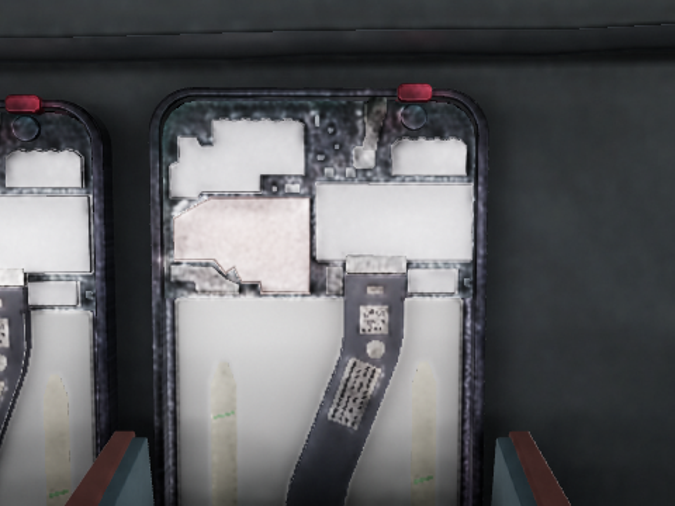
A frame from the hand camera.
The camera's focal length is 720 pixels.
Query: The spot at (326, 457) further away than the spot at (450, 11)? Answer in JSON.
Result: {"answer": true}
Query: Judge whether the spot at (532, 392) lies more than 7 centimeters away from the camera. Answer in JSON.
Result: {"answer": true}
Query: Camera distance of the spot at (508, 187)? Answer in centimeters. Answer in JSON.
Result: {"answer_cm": 16.7}
